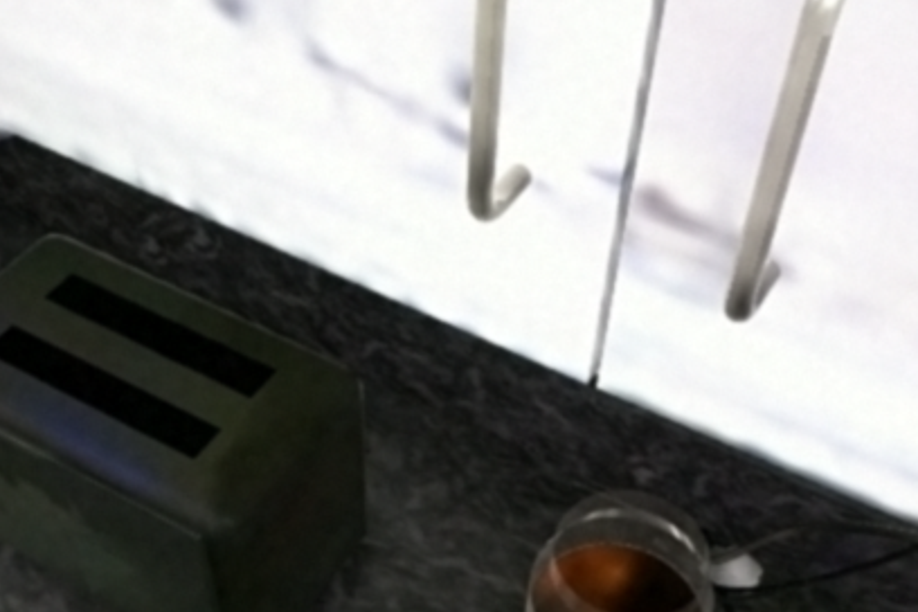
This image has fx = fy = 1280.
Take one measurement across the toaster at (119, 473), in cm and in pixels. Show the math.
True size ≈ 22.2 cm
Edge pixels: (61, 575), (216, 306)
Size in pixels = √((216 - 61)² + (575 - 306)²) = 310 px
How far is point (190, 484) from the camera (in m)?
0.755
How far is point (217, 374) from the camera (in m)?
0.810
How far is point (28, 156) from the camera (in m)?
1.098
